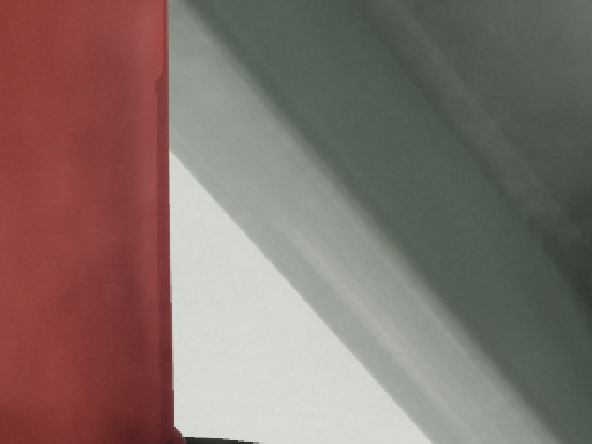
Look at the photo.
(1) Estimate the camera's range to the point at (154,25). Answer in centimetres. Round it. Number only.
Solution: 10
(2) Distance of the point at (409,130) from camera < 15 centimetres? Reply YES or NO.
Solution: NO
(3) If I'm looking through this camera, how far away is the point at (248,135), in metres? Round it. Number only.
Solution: 0.17
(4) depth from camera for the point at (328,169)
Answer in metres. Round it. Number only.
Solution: 0.18
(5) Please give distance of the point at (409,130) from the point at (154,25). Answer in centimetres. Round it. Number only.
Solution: 13
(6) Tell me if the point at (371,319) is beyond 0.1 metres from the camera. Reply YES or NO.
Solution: YES
